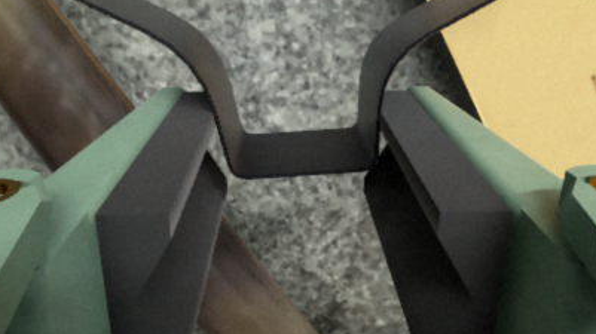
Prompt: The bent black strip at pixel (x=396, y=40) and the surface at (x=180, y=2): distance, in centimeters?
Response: 9.7

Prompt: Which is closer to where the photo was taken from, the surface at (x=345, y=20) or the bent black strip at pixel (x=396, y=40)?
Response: bent black strip at pixel (x=396, y=40)

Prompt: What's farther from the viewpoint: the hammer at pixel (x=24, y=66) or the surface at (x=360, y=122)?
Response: hammer at pixel (x=24, y=66)

